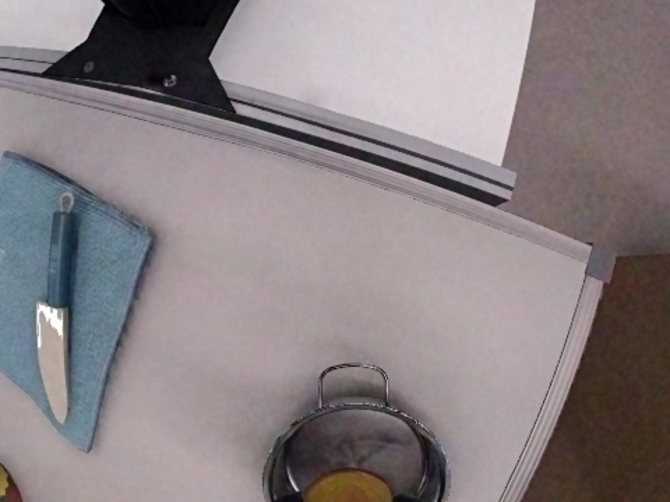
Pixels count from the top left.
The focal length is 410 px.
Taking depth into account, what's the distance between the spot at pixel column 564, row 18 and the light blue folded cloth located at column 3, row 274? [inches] approx 54.0 in
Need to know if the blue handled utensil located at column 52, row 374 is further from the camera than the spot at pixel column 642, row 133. No
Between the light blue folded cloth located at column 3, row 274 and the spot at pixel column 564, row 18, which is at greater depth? My answer is the spot at pixel column 564, row 18.
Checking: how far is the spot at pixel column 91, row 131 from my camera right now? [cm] 23.4 cm.
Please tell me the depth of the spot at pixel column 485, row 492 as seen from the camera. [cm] The depth is 20.8 cm.
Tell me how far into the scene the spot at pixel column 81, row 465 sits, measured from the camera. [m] Its depth is about 0.224 m.
